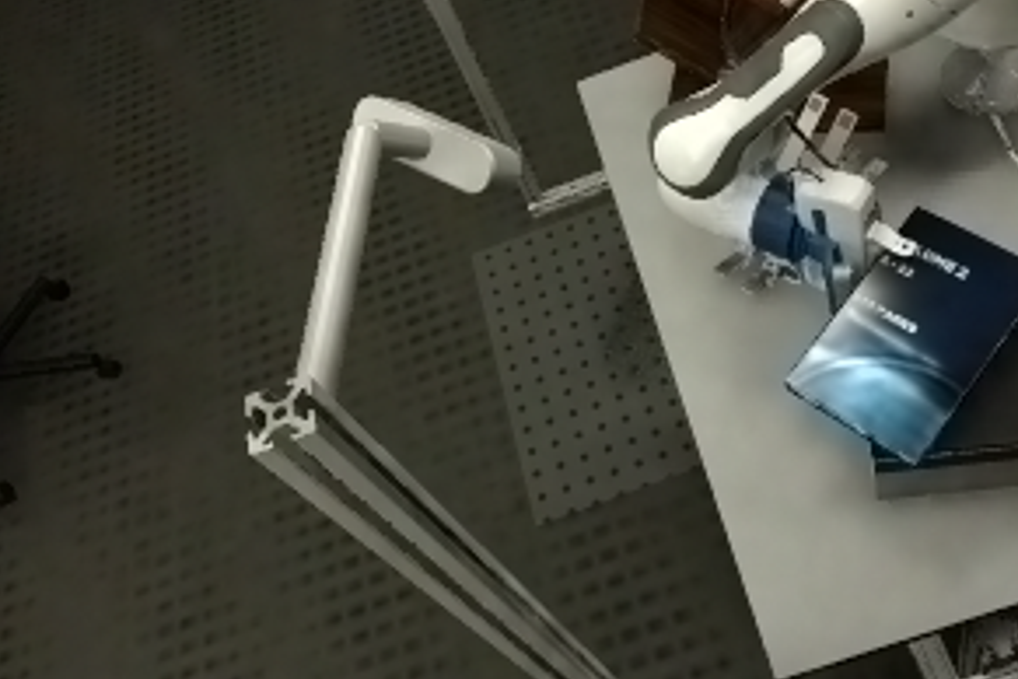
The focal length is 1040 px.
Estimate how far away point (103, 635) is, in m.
2.21
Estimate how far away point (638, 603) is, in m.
1.99
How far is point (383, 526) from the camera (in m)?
0.44
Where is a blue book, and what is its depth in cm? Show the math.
Location: (911, 386)
Opposite edges: (848, 426), (983, 238)
Span in the image = √((983 - 848)² + (426 - 238)²) = 231 px
True span ≈ 23.9 cm
Distance = focal length × true span / span in the image = 1040 × 23.9 / 231 = 107.6 cm
